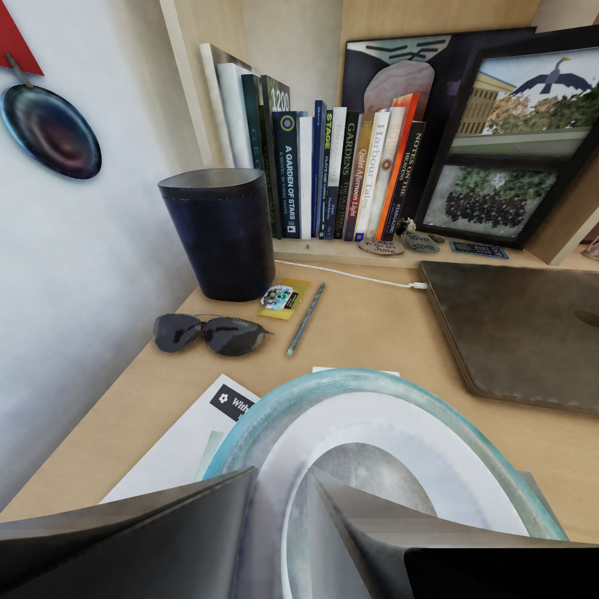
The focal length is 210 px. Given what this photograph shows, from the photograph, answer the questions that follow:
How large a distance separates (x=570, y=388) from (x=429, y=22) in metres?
0.581

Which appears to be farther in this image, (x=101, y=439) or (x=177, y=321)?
(x=177, y=321)

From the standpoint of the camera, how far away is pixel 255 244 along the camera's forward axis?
0.280 m

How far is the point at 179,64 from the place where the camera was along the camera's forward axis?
0.903 ft

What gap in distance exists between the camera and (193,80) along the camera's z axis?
0.931ft

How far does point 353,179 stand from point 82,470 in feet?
1.608

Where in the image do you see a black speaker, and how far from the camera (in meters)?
[202, 208], 0.237 meters

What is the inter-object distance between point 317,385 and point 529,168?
0.504 m

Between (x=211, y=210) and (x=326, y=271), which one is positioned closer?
(x=211, y=210)

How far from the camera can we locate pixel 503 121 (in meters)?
0.337

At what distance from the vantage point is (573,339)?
237mm

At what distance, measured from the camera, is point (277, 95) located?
0.358m

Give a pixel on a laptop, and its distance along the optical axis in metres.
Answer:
(511, 347), 0.231 metres

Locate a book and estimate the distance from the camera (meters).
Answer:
(338, 230), 0.444 meters

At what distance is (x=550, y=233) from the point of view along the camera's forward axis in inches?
14.30

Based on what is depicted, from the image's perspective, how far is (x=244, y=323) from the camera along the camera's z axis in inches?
10.22

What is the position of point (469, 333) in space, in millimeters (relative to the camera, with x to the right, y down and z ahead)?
(203, 41, 247)

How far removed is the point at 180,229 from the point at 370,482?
30.2 cm

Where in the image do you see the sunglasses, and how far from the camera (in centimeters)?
(230,343), 25.0 centimeters

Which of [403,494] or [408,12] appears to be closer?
[403,494]

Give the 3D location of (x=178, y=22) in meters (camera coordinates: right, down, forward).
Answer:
(-0.143, -0.324, 0.253)

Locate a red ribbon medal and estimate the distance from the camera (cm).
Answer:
(37,112), 22.1 cm
